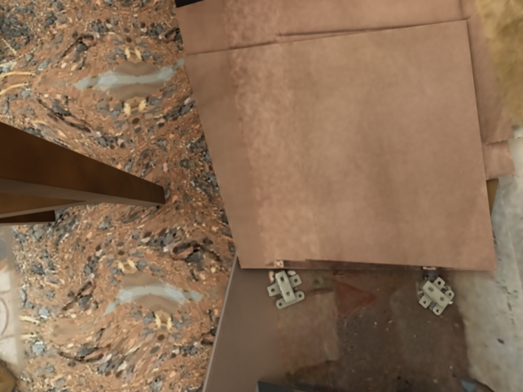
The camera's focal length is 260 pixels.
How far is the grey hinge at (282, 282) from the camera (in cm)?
44.1
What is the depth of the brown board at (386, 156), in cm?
42.0
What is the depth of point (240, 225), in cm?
42.1
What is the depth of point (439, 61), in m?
0.423
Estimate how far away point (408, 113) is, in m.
0.421
